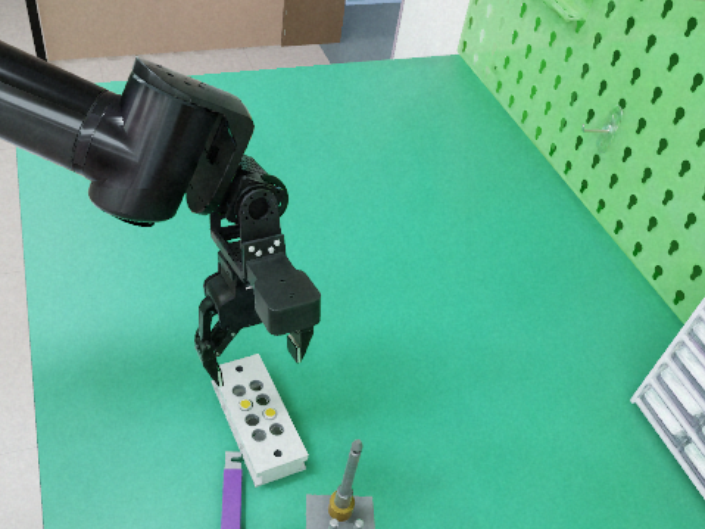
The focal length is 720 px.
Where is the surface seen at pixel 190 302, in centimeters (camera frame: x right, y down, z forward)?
(-21.4, 5.0, 94.5)

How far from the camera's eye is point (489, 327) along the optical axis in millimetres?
987

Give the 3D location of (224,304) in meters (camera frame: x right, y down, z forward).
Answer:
(-0.122, 0.038, 0.684)

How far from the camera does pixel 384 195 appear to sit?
115.9 centimetres

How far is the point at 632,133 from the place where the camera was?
1.083m

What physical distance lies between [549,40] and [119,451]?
36.85 inches

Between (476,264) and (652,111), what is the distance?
32.1 centimetres

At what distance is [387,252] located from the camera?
1065mm

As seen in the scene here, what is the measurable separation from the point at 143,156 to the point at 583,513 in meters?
0.604

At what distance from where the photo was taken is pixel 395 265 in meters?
1.047

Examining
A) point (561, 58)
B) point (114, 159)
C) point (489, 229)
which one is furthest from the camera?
point (561, 58)

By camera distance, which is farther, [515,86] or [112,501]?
[515,86]

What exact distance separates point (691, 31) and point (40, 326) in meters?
0.908

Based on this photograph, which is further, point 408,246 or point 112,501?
point 408,246

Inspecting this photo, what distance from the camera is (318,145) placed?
123.1 centimetres

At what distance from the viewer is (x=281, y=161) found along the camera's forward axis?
118.6 cm

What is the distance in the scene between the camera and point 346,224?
109.7cm
